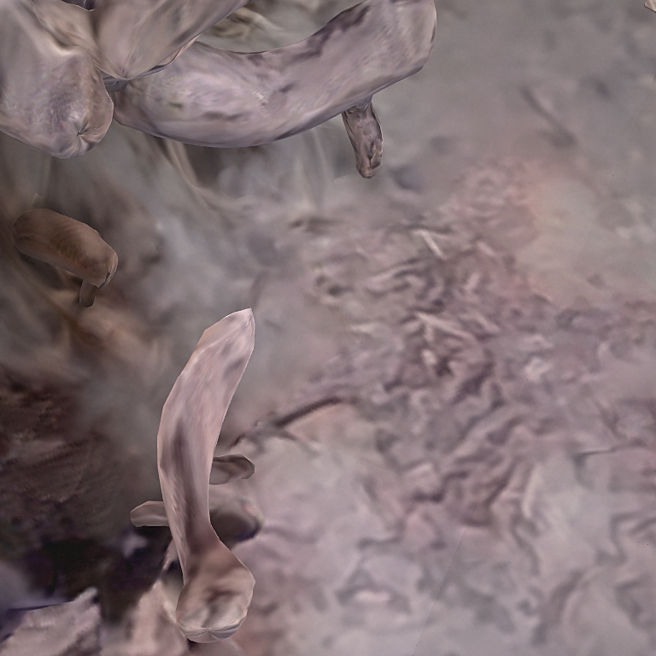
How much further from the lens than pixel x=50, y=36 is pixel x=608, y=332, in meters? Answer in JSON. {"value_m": 0.276}
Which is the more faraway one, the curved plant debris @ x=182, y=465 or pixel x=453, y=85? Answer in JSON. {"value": "pixel x=453, y=85"}
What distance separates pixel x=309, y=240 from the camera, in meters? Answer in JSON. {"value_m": 0.970}
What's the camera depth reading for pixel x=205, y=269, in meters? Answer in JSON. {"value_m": 0.939}
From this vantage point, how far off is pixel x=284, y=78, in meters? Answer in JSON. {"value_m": 0.908}
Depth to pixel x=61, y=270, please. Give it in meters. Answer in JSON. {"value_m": 0.914}
